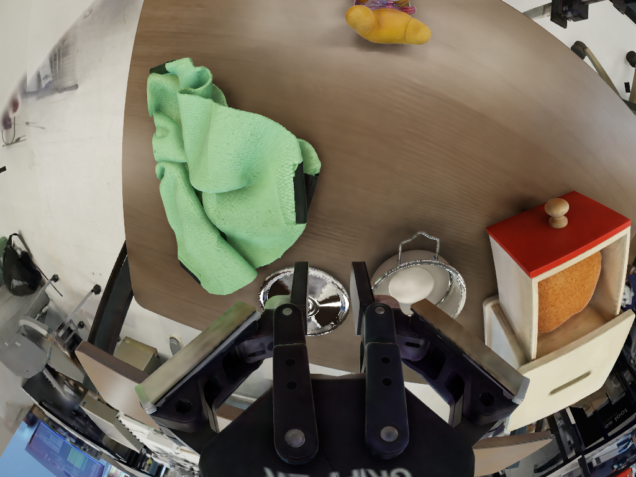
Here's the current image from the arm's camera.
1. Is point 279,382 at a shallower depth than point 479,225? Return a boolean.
True
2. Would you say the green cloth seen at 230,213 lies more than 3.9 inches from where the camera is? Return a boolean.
True
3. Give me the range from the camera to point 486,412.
The camera depth at point 486,412 is 2.7 inches.
